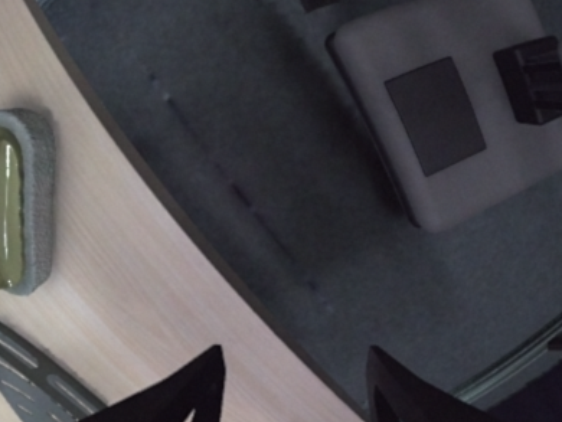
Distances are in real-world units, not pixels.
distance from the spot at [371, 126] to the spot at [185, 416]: 67.0cm.
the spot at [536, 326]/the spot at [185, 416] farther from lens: The spot at [536, 326].
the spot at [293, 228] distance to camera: 85.5cm.
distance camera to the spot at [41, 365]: 22.0cm.
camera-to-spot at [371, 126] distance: 65.9cm.
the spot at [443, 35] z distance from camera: 50.7cm.
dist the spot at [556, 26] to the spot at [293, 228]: 102.2cm.
